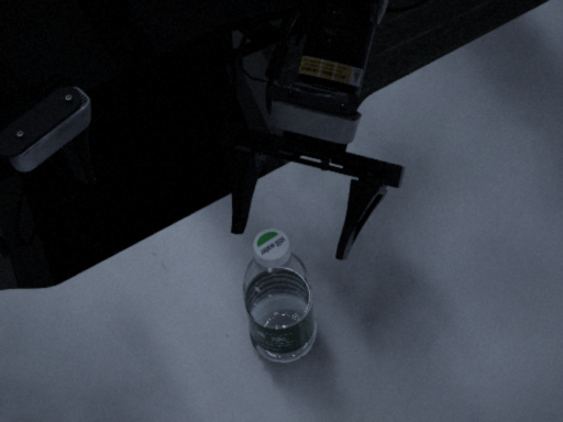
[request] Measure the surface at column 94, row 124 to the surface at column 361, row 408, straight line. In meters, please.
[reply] roughly 0.42 m
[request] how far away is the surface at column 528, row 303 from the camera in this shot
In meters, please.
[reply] roughly 1.58 m
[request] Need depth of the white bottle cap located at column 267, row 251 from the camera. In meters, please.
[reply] roughly 1.42 m
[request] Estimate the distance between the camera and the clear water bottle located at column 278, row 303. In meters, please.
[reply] roughly 1.46 m
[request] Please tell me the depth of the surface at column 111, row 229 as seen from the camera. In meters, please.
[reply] roughly 2.13 m
